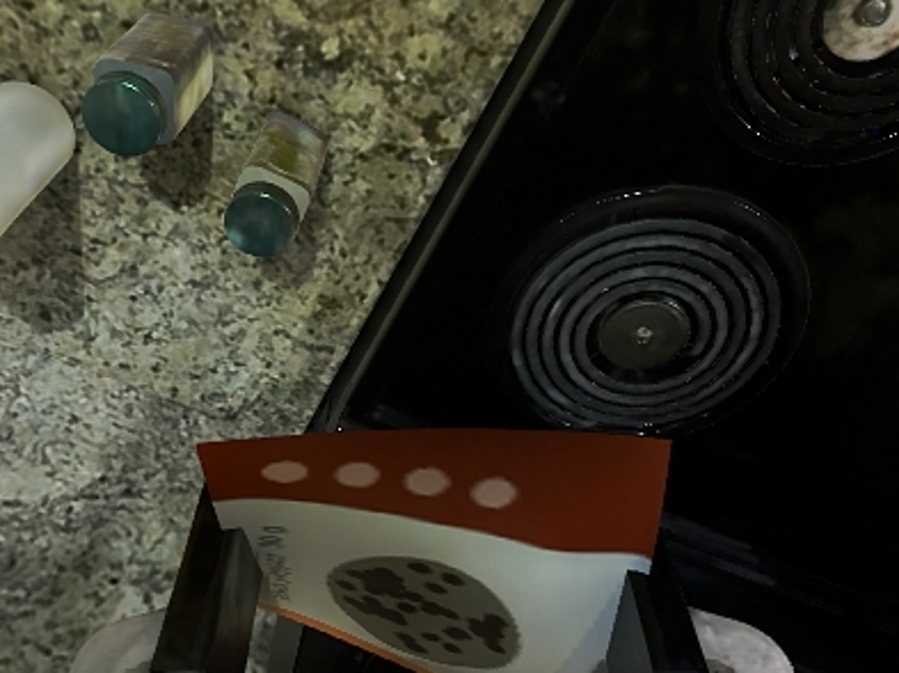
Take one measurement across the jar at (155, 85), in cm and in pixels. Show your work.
Actual size ≈ 6.3 cm
Edges: (105, 50), (194, 113)
Size in pixels = √((194 − 105)² + (113 − 50)²) = 109 px
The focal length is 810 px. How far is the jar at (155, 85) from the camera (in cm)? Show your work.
Depth = focal length × actual size ÷ size in pixels = 810 × 6.3 ÷ 109 = 46.8 cm
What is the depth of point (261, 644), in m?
0.613
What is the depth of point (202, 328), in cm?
68.6
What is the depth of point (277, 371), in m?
0.713
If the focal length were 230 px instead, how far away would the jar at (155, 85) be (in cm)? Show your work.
Depth = focal length × actual size ÷ size in pixels = 230 × 6.3 ÷ 109 = 13.3 cm
